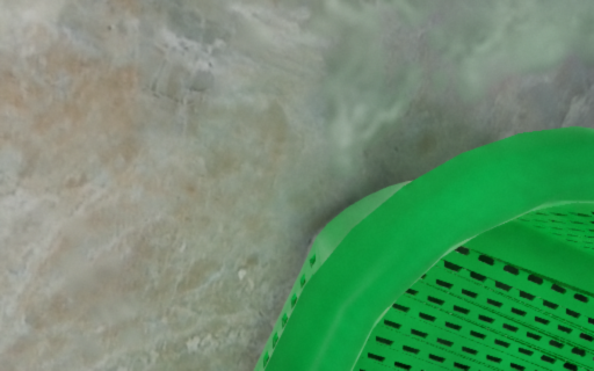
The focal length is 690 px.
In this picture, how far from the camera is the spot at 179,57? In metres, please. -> 0.211 m
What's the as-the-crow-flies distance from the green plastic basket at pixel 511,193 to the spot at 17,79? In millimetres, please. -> 144 mm
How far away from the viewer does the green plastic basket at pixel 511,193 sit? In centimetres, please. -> 13.3 cm
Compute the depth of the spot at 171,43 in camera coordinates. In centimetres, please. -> 20.9 cm
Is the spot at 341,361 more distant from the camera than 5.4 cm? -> yes
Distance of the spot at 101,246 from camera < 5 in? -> no
